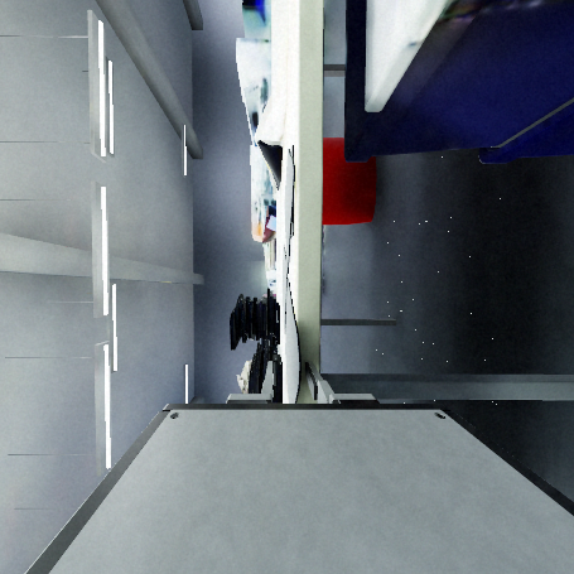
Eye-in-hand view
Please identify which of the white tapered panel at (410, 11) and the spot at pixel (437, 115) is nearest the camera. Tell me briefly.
Pretty sure it's the white tapered panel at (410, 11).
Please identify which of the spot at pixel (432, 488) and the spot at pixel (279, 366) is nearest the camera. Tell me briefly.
Pretty sure it's the spot at pixel (432, 488).
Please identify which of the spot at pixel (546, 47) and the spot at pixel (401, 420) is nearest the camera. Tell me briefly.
Pretty sure it's the spot at pixel (401, 420).
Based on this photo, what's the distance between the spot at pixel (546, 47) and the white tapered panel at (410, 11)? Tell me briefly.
The distance is about 17.0 cm.
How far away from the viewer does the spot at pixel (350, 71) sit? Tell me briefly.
The spot at pixel (350, 71) sits about 41.8 cm away.
